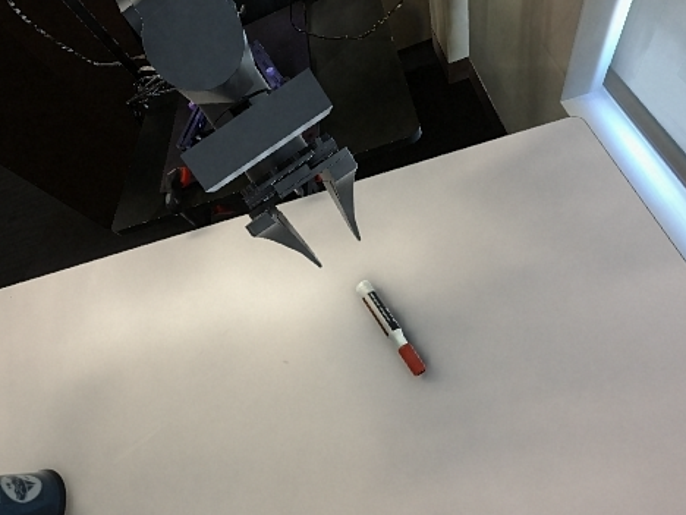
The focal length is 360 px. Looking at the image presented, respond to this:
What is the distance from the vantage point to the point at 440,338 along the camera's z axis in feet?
1.314

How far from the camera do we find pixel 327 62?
2.163 ft

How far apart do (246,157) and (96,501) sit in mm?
478

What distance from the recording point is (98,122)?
133.7cm

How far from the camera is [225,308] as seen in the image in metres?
0.501

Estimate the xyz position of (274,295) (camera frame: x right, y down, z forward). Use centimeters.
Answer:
(-9.4, 4.9, 48.6)

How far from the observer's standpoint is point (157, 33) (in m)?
0.191

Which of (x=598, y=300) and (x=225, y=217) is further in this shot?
(x=225, y=217)

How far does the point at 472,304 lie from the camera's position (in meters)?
0.406

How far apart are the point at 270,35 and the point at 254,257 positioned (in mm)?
530

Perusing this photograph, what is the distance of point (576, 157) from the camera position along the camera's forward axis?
444mm

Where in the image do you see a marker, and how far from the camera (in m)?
[392, 327], 0.402 m

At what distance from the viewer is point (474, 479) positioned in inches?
13.41

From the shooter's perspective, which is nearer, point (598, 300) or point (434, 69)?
point (598, 300)

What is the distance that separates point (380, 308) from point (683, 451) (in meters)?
0.267

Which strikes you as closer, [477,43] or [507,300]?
[507,300]

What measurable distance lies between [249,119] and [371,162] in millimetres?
1503

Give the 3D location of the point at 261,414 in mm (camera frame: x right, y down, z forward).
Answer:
(-95, 177, 422)
